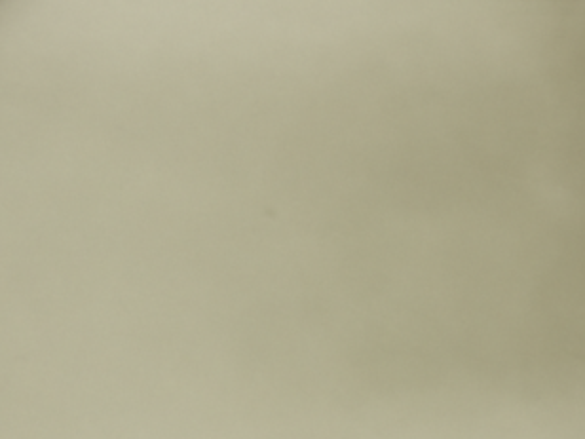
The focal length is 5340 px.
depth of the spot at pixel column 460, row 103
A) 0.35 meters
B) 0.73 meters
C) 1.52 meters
C
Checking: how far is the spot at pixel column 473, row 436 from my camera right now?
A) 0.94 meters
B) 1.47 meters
B
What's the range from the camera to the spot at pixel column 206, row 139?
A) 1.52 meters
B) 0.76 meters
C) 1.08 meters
A
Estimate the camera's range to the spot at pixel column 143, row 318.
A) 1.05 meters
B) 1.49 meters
B
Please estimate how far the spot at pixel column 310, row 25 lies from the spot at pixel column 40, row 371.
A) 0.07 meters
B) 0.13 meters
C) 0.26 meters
B
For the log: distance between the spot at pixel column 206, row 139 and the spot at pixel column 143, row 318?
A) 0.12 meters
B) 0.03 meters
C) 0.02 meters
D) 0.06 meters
D
